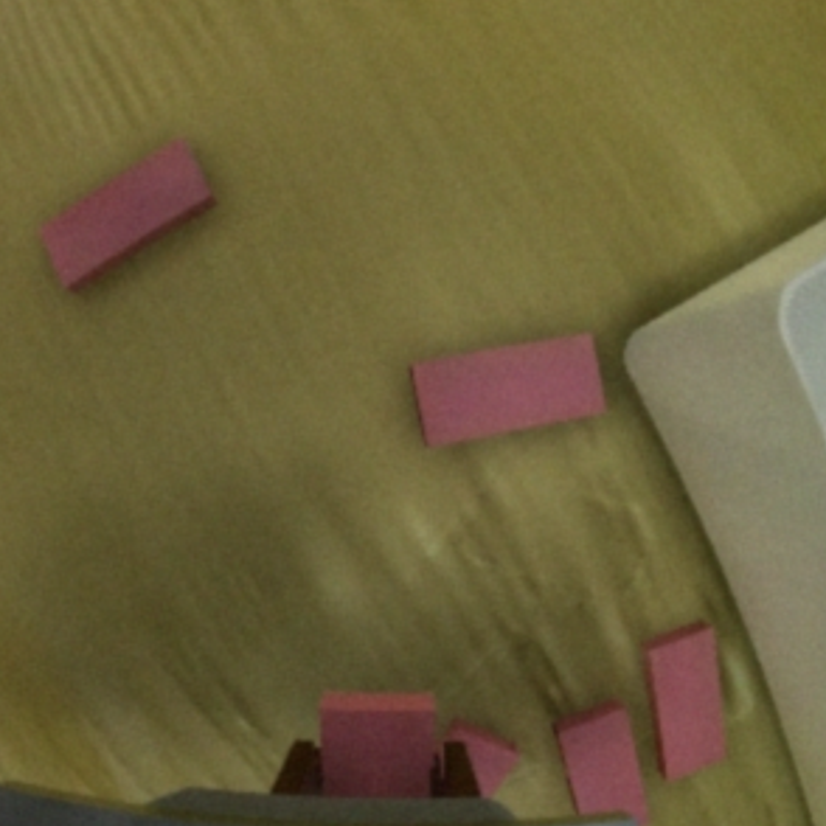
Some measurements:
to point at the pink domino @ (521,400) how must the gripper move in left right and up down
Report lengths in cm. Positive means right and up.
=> 3.3, 7.6
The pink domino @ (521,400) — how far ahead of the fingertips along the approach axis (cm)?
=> 4.1
